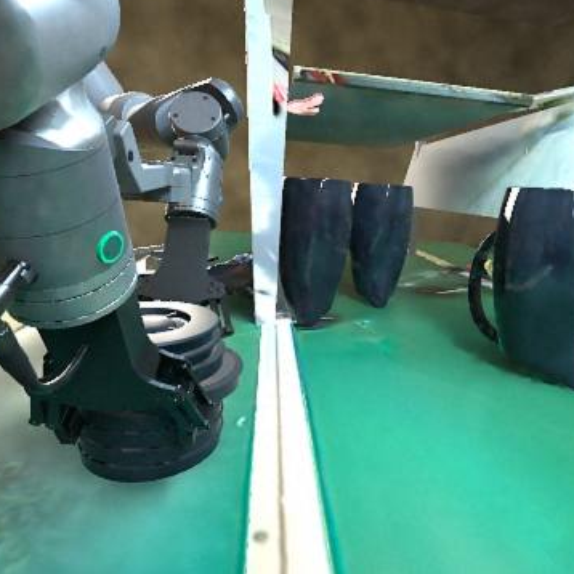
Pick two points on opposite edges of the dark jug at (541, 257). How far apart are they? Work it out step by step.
Actual size: about 21.5 cm
Edges: (520, 365), (556, 187)
Size in the image = sqrt((556 - 520)^2 + (365 - 187)^2) = 182 px
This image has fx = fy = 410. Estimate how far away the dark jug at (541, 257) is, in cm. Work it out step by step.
Depth = focal length * actual size / size in the image = 410 * 21.5 / 182 = 48.4 cm
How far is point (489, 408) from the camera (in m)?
0.433
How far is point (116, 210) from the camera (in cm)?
17.4
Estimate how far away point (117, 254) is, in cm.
17.8
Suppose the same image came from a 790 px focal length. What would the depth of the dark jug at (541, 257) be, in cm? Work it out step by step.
Depth = focal length * actual size / size in the image = 790 * 21.5 / 182 = 93.3 cm
